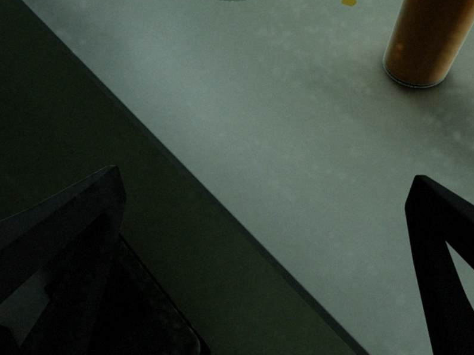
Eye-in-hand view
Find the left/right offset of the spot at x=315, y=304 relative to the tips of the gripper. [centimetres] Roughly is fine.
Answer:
Approximately 4 centimetres to the right.
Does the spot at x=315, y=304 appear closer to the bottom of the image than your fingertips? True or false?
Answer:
True.
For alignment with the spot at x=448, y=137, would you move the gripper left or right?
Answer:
Should be right.
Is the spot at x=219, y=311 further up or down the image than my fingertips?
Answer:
In the image, the spot at x=219, y=311 appears further down.
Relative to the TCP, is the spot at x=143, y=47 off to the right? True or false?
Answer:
False.
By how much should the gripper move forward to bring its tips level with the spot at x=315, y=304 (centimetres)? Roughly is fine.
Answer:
Close to 7 centimetres.
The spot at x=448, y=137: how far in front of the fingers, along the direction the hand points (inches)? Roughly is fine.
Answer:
The spot at x=448, y=137 is 8 inches ahead.
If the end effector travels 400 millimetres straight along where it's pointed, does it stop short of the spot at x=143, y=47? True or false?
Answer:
False.
